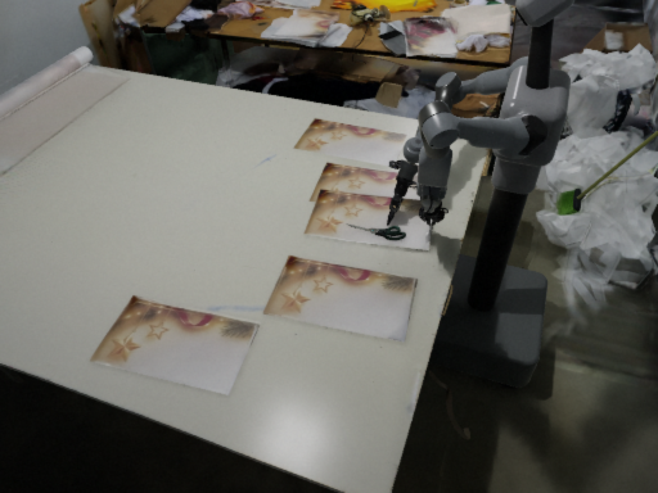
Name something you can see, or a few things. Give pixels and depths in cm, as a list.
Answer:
- paper sheets (318,27): 342.5 cm

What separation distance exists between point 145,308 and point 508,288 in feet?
5.477

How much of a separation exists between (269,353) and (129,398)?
441 mm

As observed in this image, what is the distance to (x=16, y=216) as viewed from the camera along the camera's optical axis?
87.68 inches

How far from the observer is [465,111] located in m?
3.497

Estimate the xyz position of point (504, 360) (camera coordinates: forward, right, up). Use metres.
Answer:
(2.309, 0.763, -0.495)

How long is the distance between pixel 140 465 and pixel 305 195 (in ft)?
4.444

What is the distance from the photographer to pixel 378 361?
5.487ft

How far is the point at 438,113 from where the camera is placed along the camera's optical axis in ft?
4.665

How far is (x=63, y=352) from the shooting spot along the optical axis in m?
1.736

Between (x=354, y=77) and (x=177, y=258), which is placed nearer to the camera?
(x=177, y=258)

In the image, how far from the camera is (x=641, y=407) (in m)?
2.385

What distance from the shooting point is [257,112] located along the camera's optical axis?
2.746m

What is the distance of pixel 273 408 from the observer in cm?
157.0

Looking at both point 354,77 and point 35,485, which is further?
point 354,77

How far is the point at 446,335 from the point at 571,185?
1.618 meters

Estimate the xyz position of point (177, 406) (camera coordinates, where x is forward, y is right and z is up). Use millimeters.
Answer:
(1586, -451, -478)

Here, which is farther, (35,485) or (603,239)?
(603,239)
